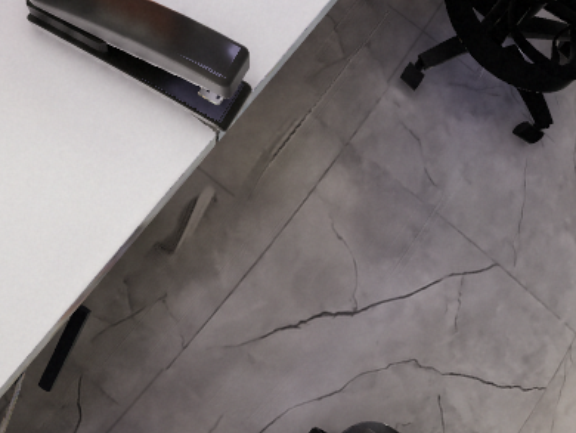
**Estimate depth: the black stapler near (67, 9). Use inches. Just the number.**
11.5

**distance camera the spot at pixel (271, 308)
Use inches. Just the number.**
46.0

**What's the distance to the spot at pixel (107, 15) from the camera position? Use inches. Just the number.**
11.3

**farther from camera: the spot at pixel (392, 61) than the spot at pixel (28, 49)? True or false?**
true

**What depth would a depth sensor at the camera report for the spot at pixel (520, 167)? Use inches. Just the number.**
52.0

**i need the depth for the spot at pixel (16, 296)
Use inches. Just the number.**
12.1

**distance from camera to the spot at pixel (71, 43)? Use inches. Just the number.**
12.8

